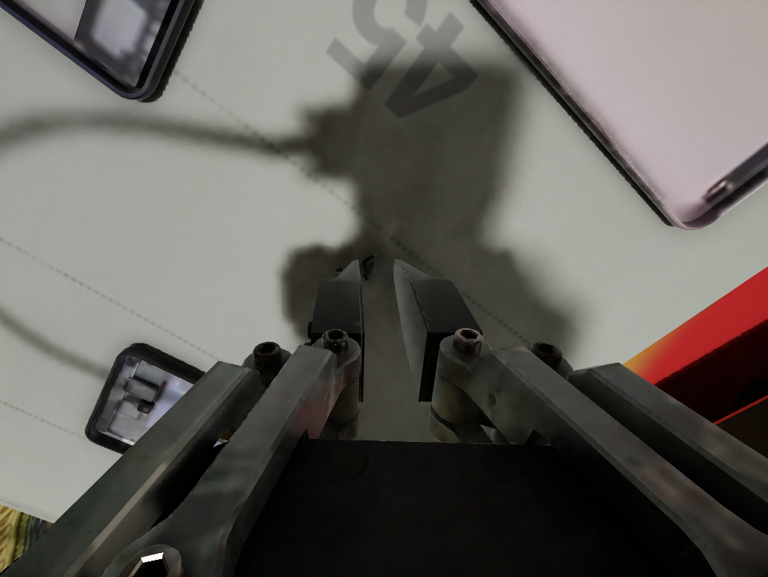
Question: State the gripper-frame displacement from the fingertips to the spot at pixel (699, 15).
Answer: 89mm right, 77mm up and 7mm forward to get there.

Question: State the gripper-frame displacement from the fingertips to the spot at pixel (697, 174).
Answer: 109mm right, 33mm up and 7mm forward to get there.

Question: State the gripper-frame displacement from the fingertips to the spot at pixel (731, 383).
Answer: 377mm right, 188mm down and 158mm forward to get there.

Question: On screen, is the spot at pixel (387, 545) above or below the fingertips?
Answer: In the frame, the spot at pixel (387, 545) is below the fingertips.

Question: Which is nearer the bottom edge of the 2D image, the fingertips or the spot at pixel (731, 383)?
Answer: The spot at pixel (731, 383) is closer to the bottom edge than the fingertips.

